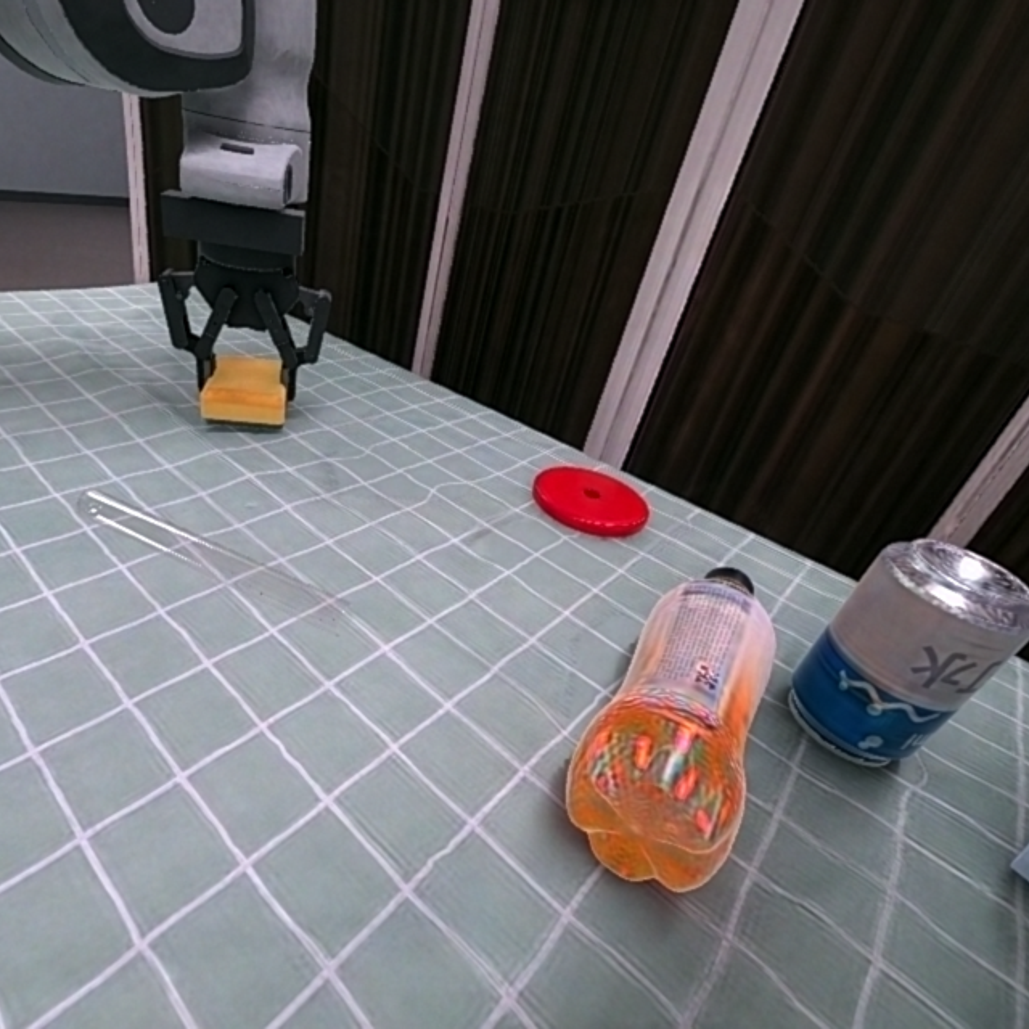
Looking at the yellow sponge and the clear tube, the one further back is the yellow sponge.
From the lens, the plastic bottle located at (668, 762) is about 22.2cm away.
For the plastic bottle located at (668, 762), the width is 6.0cm.
